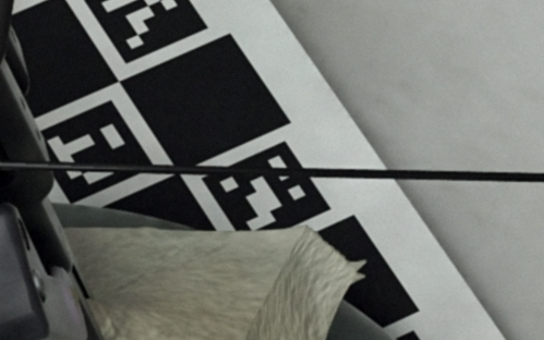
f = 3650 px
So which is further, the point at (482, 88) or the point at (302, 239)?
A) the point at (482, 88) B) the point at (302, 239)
A
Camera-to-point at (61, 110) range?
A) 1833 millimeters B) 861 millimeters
B
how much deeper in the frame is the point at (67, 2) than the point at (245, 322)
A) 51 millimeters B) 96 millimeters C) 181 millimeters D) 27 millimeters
C
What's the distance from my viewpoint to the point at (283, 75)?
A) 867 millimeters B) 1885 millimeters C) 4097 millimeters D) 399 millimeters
A
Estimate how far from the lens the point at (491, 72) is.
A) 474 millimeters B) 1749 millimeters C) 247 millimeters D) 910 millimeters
D
